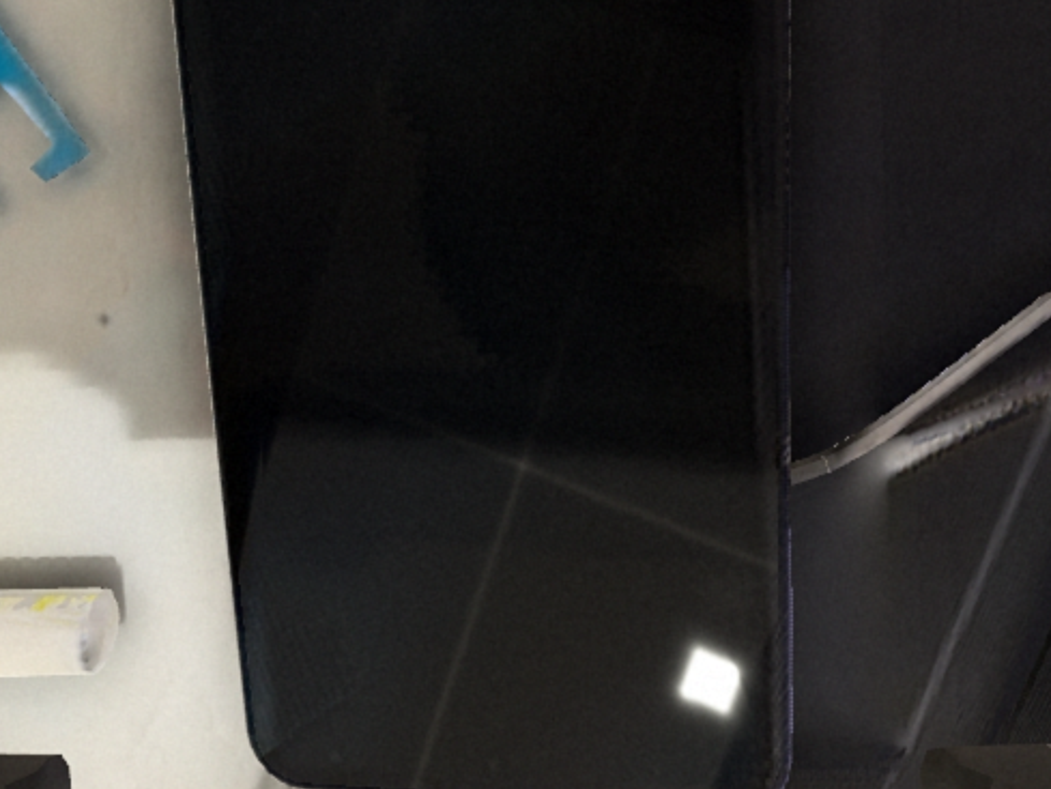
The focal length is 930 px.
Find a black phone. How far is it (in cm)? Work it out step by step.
Position in the image: (596, 218)
Opposite edges: (189, 184), (790, 184)
Apparent size = 790 − 189 = 601 px
Real size ≈ 7.8 cm
Depth = focal length × real size ÷ apparent size = 930 × 7.8 ÷ 601 = 12.1 cm
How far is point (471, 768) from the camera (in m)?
0.13
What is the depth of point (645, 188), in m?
0.12
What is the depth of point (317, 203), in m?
0.12
